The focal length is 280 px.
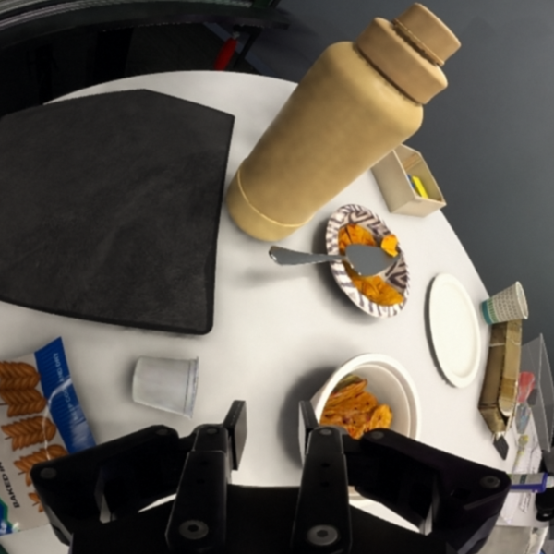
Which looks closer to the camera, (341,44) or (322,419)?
(341,44)

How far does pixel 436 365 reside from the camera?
39.5 cm

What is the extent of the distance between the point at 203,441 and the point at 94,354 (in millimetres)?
162

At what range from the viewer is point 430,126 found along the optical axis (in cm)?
126.3

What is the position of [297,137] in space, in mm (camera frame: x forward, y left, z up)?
(185, -15, 101)

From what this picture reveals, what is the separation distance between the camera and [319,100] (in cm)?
15.7

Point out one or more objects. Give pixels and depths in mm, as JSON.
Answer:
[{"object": "black wedge", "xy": [105, 174], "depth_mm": 235}, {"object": "tan water bottle", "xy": [342, 95], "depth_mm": 146}, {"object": "brown cardboard box", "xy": [491, 400], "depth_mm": 415}, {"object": "open box", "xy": [398, 188], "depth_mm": 435}, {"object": "white plate", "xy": [451, 355], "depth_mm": 425}]

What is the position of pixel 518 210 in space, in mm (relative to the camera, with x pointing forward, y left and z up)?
(1156, -1382, 373)

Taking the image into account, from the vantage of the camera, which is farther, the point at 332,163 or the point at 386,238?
the point at 386,238

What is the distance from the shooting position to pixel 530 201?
1.08 meters

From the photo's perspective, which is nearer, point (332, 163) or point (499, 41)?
point (332, 163)

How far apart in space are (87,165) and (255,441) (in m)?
0.32

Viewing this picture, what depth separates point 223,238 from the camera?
0.28m

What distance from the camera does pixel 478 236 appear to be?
4.667 feet

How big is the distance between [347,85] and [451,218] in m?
1.73

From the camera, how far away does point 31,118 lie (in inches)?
7.87

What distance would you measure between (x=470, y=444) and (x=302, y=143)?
597 millimetres

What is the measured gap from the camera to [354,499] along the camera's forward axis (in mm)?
190
